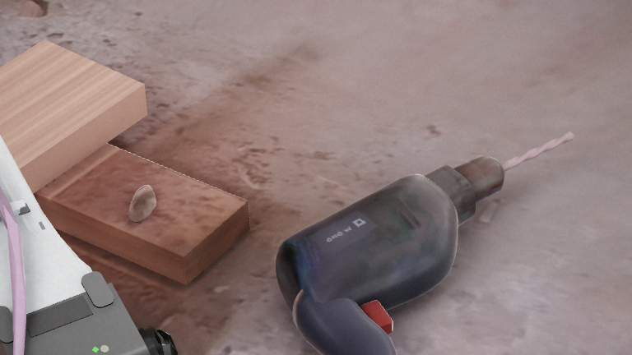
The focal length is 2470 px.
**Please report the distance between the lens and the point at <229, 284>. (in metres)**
1.88m

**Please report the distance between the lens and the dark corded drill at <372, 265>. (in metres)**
1.81m

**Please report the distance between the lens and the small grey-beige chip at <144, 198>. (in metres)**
1.91m

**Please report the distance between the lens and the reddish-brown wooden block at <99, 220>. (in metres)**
1.90m

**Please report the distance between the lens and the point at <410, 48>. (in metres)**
2.13m

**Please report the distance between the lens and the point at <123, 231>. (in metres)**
1.89m

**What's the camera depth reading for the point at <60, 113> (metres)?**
1.96m

